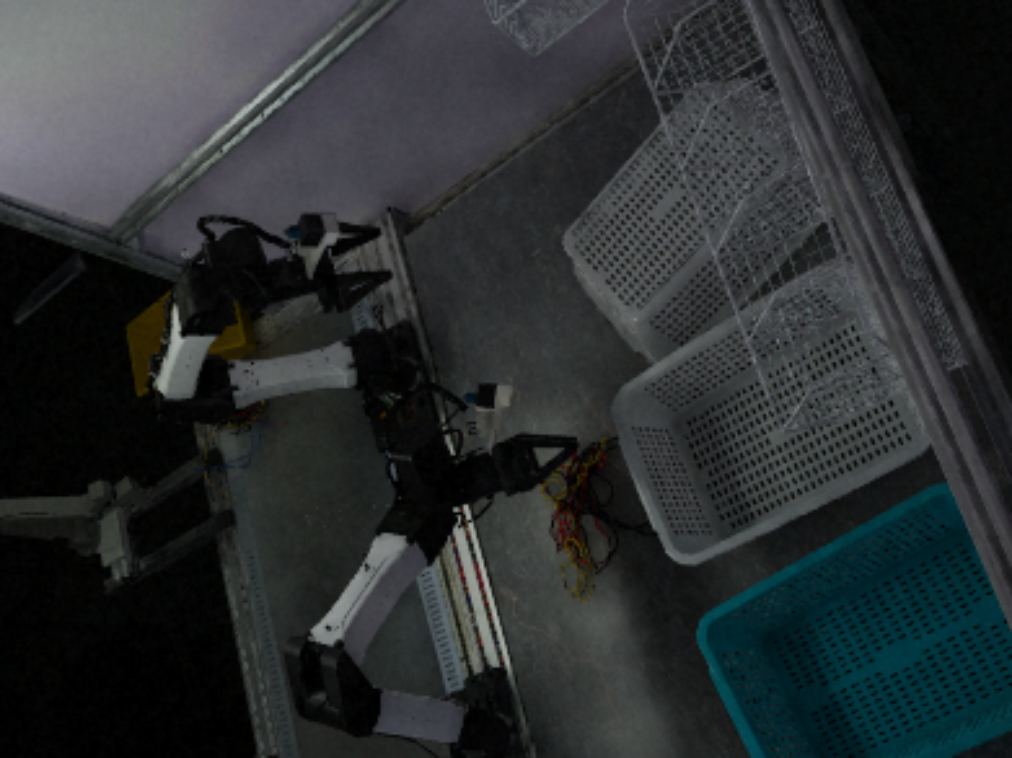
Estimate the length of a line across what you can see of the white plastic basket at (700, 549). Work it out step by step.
Physical span ≈ 26.7 cm
Edge pixels: (714, 327), (807, 513)
Span in the image = √((807 - 714)² + (513 - 327)²) = 208 px
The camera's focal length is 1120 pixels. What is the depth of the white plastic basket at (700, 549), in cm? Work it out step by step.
Distance from the camera = focal length · physical span / span in the image = 1120 · 26.7 / 208 = 143.8 cm
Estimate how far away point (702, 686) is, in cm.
149.6
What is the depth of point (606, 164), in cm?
167.7
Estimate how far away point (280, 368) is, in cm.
174.5
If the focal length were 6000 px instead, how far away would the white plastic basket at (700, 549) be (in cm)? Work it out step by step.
Distance from the camera = focal length · physical span / span in the image = 6000 · 26.7 / 208 = 770.2 cm
